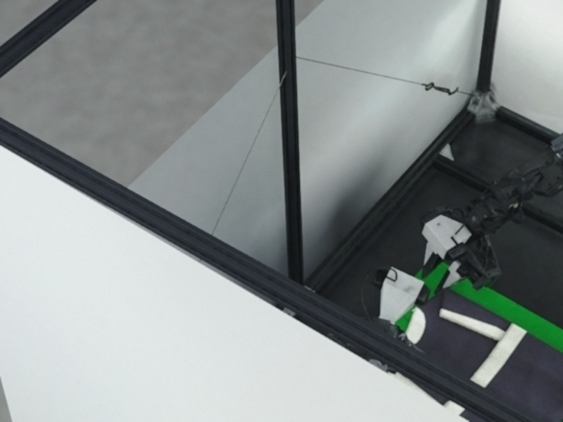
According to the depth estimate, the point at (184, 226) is 1.6 metres from the camera.
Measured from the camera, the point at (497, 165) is 3.0 metres away.
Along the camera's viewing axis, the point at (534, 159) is 2.6 metres out.
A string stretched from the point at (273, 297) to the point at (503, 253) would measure 1.4 metres.
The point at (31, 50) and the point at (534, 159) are 1.0 metres apart.
